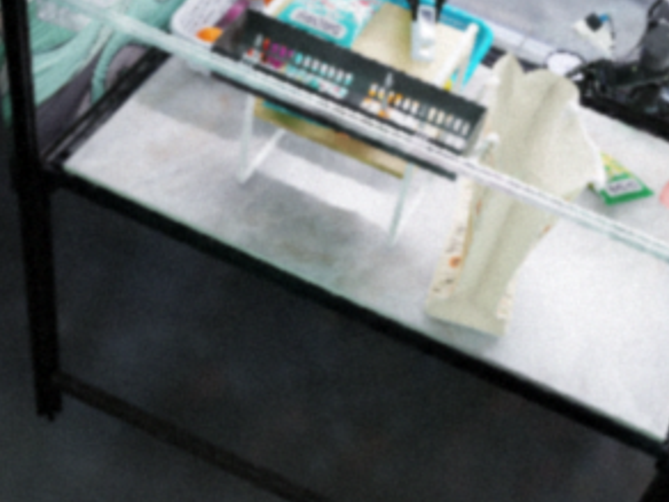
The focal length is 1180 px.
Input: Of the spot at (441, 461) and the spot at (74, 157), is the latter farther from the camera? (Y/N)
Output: N
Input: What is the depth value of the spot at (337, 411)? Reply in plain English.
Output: 2.71 m, roughly.
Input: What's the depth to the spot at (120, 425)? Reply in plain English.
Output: I'd say 2.61 m.
